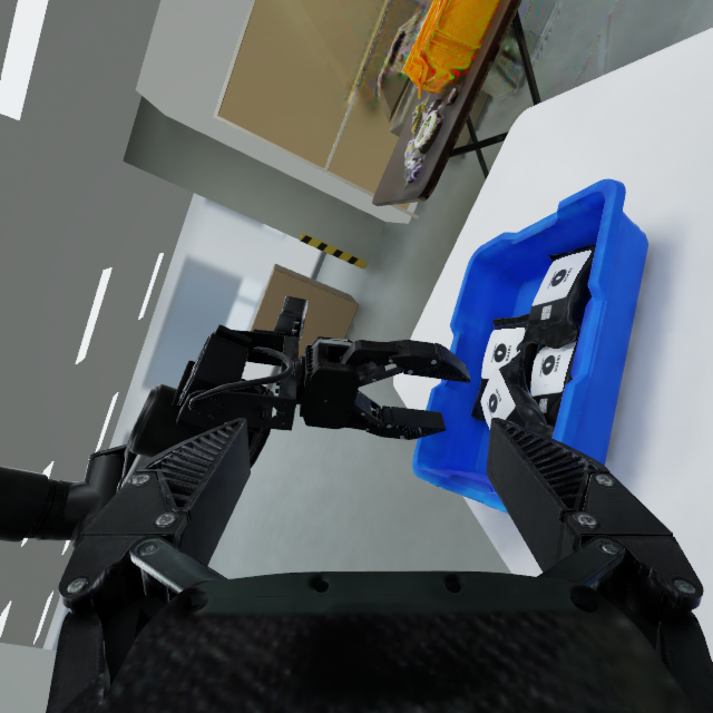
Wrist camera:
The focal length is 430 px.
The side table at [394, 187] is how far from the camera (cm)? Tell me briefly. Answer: 162.8 cm.
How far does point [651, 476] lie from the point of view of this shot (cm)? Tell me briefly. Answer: About 34.6 cm.
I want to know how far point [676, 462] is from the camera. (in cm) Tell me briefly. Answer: About 33.2 cm.
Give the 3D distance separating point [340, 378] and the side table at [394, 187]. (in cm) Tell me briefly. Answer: Approximately 140.1 cm.
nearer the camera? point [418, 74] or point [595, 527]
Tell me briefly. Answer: The closer one is point [595, 527].
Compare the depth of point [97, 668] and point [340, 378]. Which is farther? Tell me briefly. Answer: Point [340, 378] sits farther back.
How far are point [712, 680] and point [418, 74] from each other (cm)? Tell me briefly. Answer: Close to 167.8 cm.
